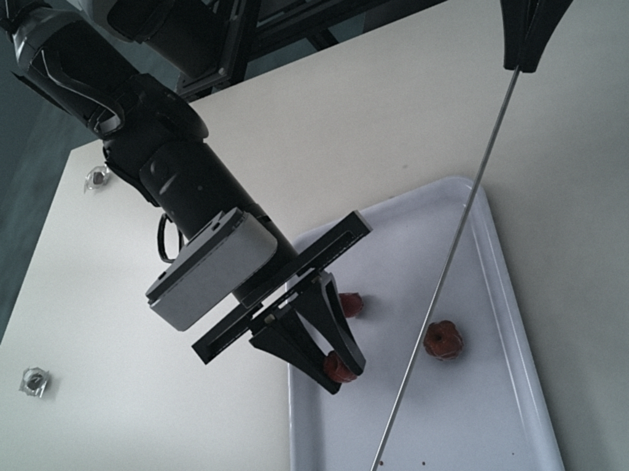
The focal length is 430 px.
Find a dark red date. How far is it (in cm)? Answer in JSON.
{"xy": [450, 345], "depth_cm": 29.2}
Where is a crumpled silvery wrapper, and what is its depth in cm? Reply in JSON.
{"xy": [36, 383], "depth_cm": 61.5}
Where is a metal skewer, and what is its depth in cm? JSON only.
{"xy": [414, 353], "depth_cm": 19.8}
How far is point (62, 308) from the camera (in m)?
0.684
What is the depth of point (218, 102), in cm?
62.5
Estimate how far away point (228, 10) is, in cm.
72.5
